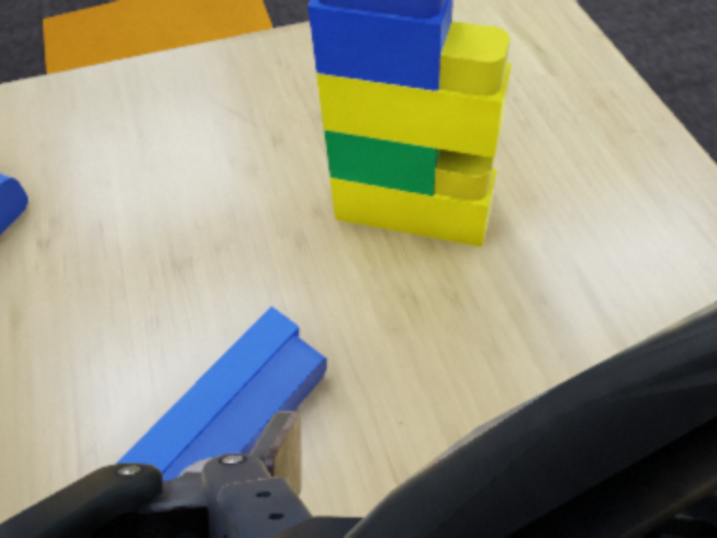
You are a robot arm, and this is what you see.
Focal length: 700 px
pointing at the green block at column 351, row 154: required horizontal and vertical move
(Unit: cm) Don't use digits.
=> Three centimetres left / ten centimetres up
How far from the tips of my gripper is the large yellow block at column 462, row 210 (cm)? Don't use digits.
=> Twenty-four centimetres
What forward distance along the tool axis separates the fingertips from the point at column 701, row 241 (cm)? Don't use digits.
=> Twenty-five centimetres
Is the yellow block at column 452, row 113 higher or lower than the gripper's aim point in the wrist camera, and by what distance (cm)? Don't use digits.
=> Twelve centimetres up
How far forward is the yellow block at column 452, row 113, measured from the fingertips along where the gripper points (cm)? Don't use digits.
=> Seventeen centimetres
